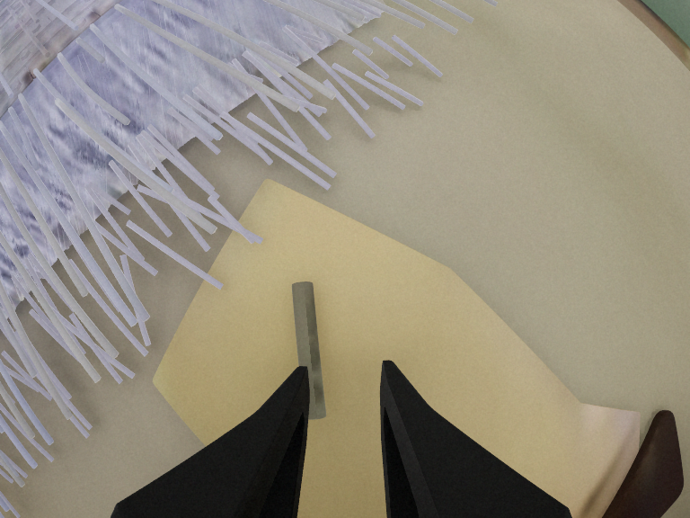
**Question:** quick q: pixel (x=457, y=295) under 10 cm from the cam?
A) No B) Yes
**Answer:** A

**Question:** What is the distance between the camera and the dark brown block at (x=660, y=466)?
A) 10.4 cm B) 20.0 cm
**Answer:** A

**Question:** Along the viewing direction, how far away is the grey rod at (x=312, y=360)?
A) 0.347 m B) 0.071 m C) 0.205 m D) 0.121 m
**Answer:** D

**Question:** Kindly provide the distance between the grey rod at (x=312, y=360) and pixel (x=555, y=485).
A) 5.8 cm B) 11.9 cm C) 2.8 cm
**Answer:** B

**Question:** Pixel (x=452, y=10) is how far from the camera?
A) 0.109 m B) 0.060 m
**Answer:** A

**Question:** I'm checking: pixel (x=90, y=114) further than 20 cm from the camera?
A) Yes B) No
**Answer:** B

